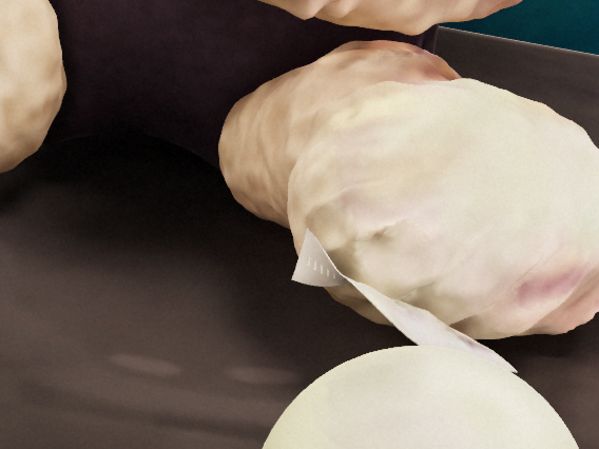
The spot at pixel (314,52) sits 59.4 centimeters from the camera.
The z-distance from the camera to the spot at pixel (105,82) is 60.9 centimeters.
Between the spot at pixel (87,136) and the spot at pixel (443,2), the one closer to the camera is the spot at pixel (443,2).
In the real scene, the spot at pixel (443,2) and the spot at pixel (314,52) are separated by 5.1 centimeters, point to point.
Along the camera's viewing axis, the spot at pixel (140,357) is 55.7 centimeters out.
The distance from the spot at pixel (145,412) to the spot at pixel (105,82) is 10.7 centimeters.
